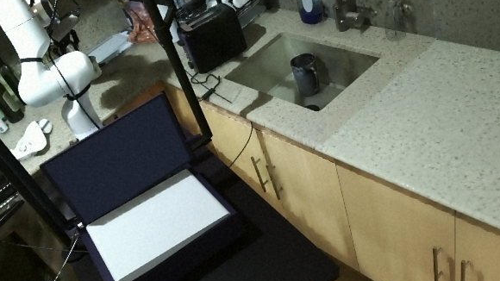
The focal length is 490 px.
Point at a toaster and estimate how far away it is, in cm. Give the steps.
Location: (210, 41)
Edge pixels: (184, 53), (239, 22)
Span in the image = √((239 − 184)² + (53 − 22)²) = 63 px
Actual span ≈ 26.1 cm
Distance from the camera = focal length × actual span ÷ span in the image = 490 × 26.1 ÷ 63 = 203.0 cm
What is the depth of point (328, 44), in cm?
198.6
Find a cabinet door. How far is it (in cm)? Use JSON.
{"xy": [311, 205], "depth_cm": 200.1}
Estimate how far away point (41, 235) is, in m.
2.088
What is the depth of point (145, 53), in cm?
243.0
